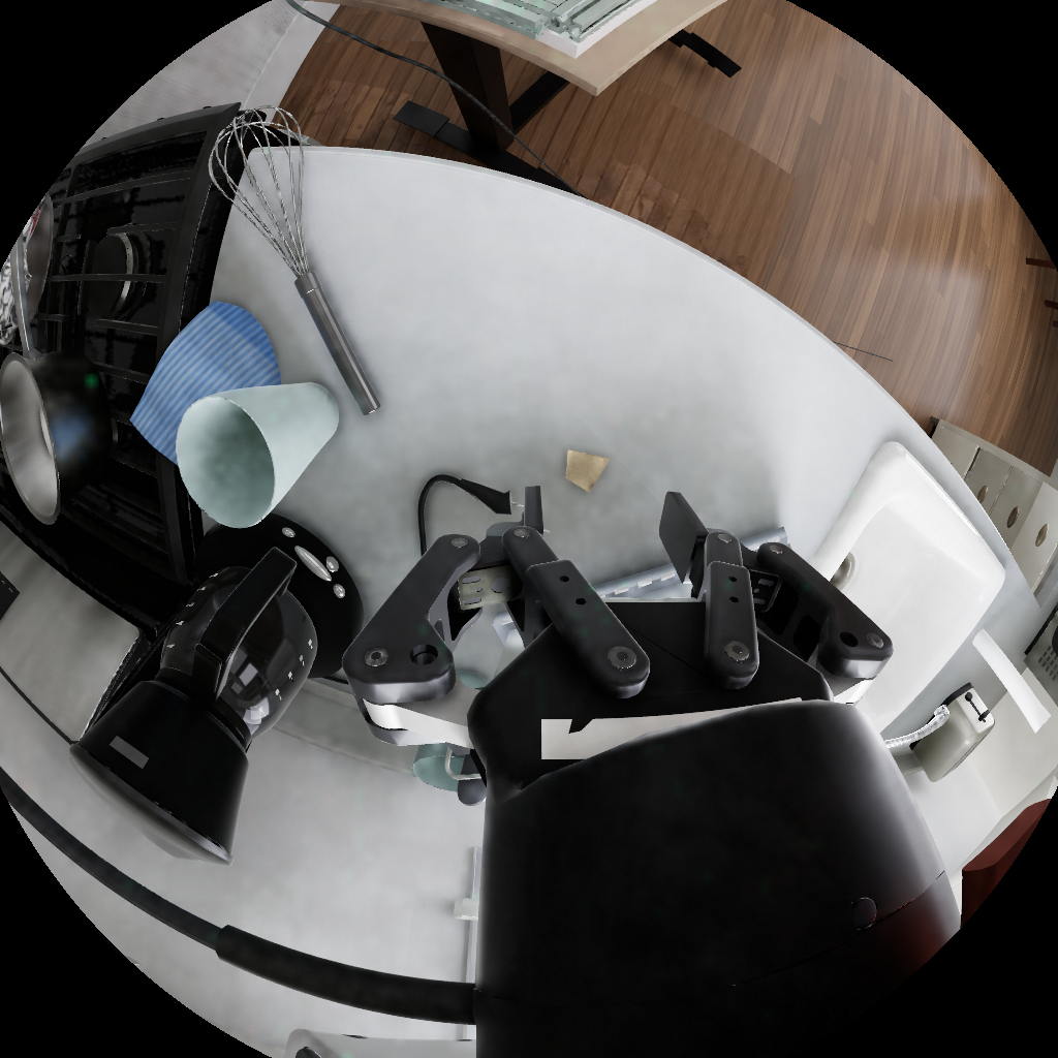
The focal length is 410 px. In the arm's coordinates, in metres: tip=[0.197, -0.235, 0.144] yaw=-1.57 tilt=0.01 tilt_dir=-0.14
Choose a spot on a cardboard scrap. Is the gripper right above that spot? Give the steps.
Cardboard scrap: pixel (584, 464)
Spot straight below the gripper: (569, 416)
Offset right in the image ≈ 0.015 m
Offset up in the image ≈ -0.040 m
Image right, in the arm's axes = (cos(yaw), sin(yaw)) = (cos(-1.57), sin(-1.57)) = (0.001, -1.000)
Image up, in the arm's axes = (-sin(yaw), cos(yaw)) = (1.000, 0.001)
Move = offset right × image right + offset up × image up = 0.015 × (0.001, -1.000) + (-0.040) × (1.000, 0.001) = (-0.040, -0.015) m
New position = tip + move = (0.197, -0.235) + (-0.040, -0.015) = (0.157, -0.250) m
Length of the move = √((-0.040)² + (-0.015)²) = 0.043 m
Lined up (within 0.02 m)? 0.043 ≥ 0.02, so no
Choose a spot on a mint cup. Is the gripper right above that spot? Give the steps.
Mint cup: pixel (236, 480)
Spot straight below the gripper: (569, 416)
Offset right in the image ≈ -0.249 m
Offset up in the image ≈ -0.023 m
Image right, in the arm's axes = (cos(yaw), sin(yaw)) = (cos(-1.57), sin(-1.57)) = (0.001, -1.000)
Image up, in the arm's axes = (-sin(yaw), cos(yaw)) = (1.000, 0.001)
Move = offset right × image right + offset up × image up = -0.249 × (0.001, -1.000) + (-0.023) × (1.000, 0.001) = (-0.023, 0.249) m
New position = tip + move = (0.197, -0.235) + (-0.023, 0.249) = (0.174, 0.014) m
Length of the move = √((-0.023)² + 0.249²) = 0.250 m
Lined up (within 0.02 m)? 0.250 ≥ 0.02, so no
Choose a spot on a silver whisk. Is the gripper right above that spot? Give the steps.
Silver whisk: pixel (342, 362)
Spot straight below the gripper: (569, 416)
Offset right in the image ≈ -0.177 m
Offset up in the image ≈ 0.049 m
Image right, in the arm's axes = (cos(yaw), sin(yaw)) = (cos(-1.57), sin(-1.57)) = (0.001, -1.000)
Image up, in the arm's axes = (-sin(yaw), cos(yaw)) = (1.000, 0.001)
Move = offset right × image right + offset up × image up = -0.177 × (0.001, -1.000) + 0.049 × (1.000, 0.001) = (0.049, 0.177) m
New position = tip + move = (0.197, -0.235) + (0.049, 0.177) = (0.246, -0.058) m
Length of the move = √(0.049² + 0.177²) = 0.184 m
Lined up (within 0.02 m)? 0.184 ≥ 0.02, so no
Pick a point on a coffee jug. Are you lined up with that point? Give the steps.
Coffee jug: pixel (254, 653)
Spot straight below the gripper: (569, 416)
Offset right in the image ≈ -0.255 m
Offset up in the image ≈ -0.159 m
Image right, in the arm's axes = (cos(yaw), sin(yaw)) = (cos(-1.57), sin(-1.57)) = (0.001, -1.000)
Image up, in the arm's axes = (-sin(yaw), cos(yaw)) = (1.000, 0.001)
Move = offset right × image right + offset up × image up = -0.255 × (0.001, -1.000) + (-0.159) × (1.000, 0.001) = (-0.159, 0.255) m
New position = tip + move = (0.197, -0.235) + (-0.159, 0.255) = (0.038, 0.020) m
Length of the move = √((-0.159)² + 0.255²) = 0.301 m
Lined up (within 0.02 m)? 0.301 ≥ 0.02, so no
